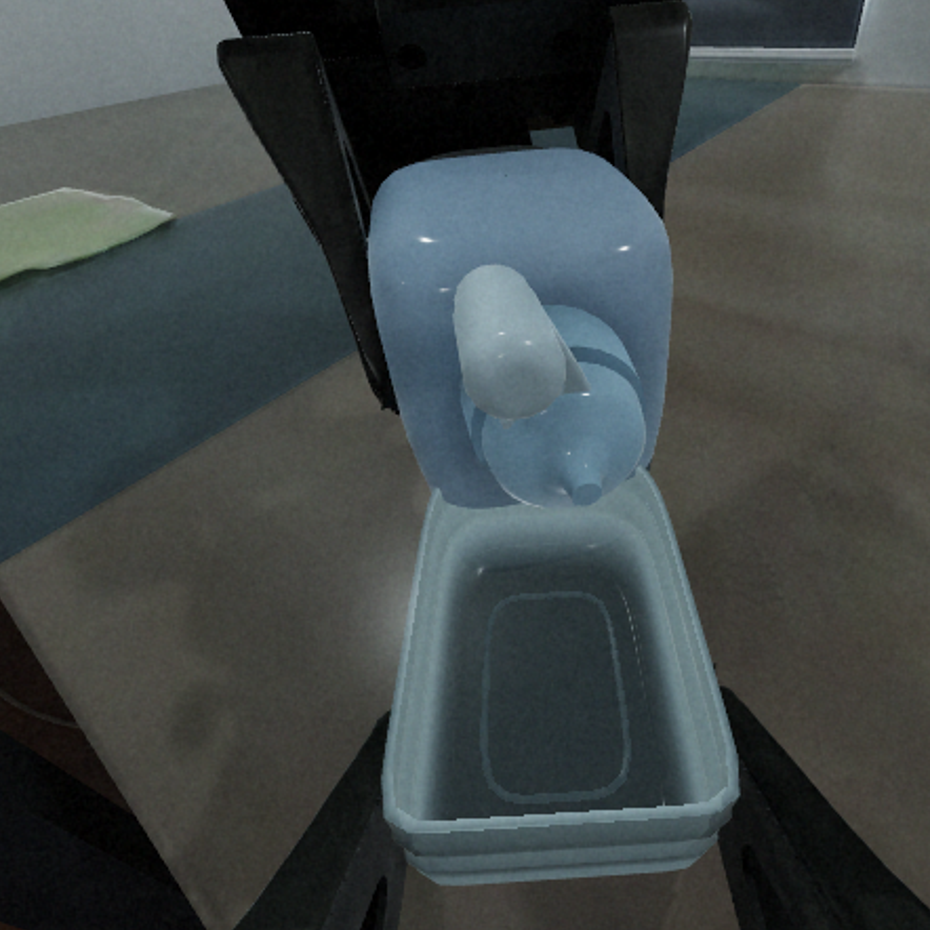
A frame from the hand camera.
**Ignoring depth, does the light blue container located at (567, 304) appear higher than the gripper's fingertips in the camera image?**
Yes.

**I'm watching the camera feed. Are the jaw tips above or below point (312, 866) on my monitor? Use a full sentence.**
In the image, the jaw tips are above point (312, 866).

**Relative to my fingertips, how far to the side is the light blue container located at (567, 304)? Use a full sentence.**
The left-right offset of the light blue container located at (567, 304) with respect to the end effector is 2 millimeters right.

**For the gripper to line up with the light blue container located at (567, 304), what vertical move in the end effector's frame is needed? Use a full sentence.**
Looking through the wrist camera, the vertical separation between the gripper's forward line and the light blue container located at (567, 304) is 64 millimeters up.

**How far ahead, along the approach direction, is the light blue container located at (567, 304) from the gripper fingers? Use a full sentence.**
The approach-axis offset between the TCP and the light blue container located at (567, 304) is 26 millimeters.

